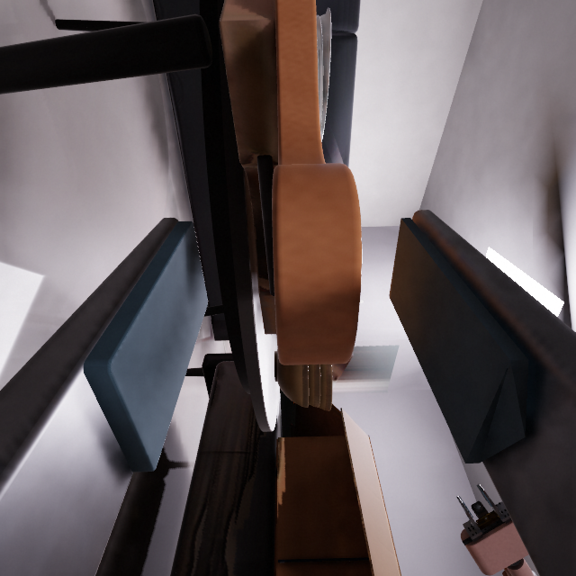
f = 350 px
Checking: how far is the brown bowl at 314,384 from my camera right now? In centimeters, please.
51.7 cm
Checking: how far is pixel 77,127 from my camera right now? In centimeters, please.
78.3 cm
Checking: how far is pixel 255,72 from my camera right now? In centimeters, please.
14.2 cm
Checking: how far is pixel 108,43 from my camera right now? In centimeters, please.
21.0 cm
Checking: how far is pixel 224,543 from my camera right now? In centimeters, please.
75.7 cm
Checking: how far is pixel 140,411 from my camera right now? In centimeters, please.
4.6 cm
